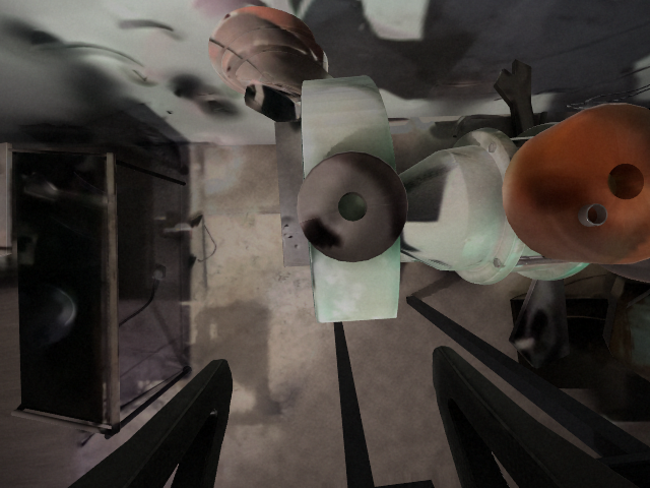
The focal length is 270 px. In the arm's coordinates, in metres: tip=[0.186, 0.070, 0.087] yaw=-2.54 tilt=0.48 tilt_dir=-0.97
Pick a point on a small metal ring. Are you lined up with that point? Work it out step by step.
Small metal ring: pixel (600, 212)
Spot straight below the gripper: (329, 316)
Error right in the picture ≈ 0.149 m
Error up in the picture ≈ 0.052 m
Picture right, in the arm's axes = (cos(yaw), sin(yaw)) = (cos(-2.54), sin(-2.54)) = (-0.824, -0.566)
Picture up, in the arm's axes = (-sin(yaw), cos(yaw)) = (0.566, -0.824)
Move = error right * picture right + error up * picture up = 0.149 * (-0.824, -0.566) + 0.052 * (0.566, -0.824) = (-0.093, -0.127) m
Goal = tip + move = (0.186, 0.070) + (-0.093, -0.127) = (0.093, -0.057) m
Distance to move = sqrt((-0.093)^2 + (-0.127)^2) = 0.157 m
Lined up (within 0.02 m)? 0.157 >= 0.02, so no
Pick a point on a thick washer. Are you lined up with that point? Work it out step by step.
Thick washer: pixel (361, 177)
Spot straight below the gripper: (329, 316)
Error right in the picture ≈ 0.019 m
Error up in the picture ≈ 0.073 m
Picture right, in the arm's axes = (cos(yaw), sin(yaw)) = (cos(-2.54), sin(-2.54)) = (-0.824, -0.566)
Picture up, in the arm's axes = (-sin(yaw), cos(yaw)) = (0.566, -0.824)
Move = error right * picture right + error up * picture up = 0.019 * (-0.824, -0.566) + 0.073 * (0.566, -0.824) = (0.026, -0.071) m
Goal = tip + move = (0.186, 0.070) + (0.026, -0.071) = (0.212, -0.001) m
Distance to move = sqrt(0.026^2 + (-0.071)^2) = 0.076 m
Lined up (within 0.02 m)? 0.076 >= 0.02, so no
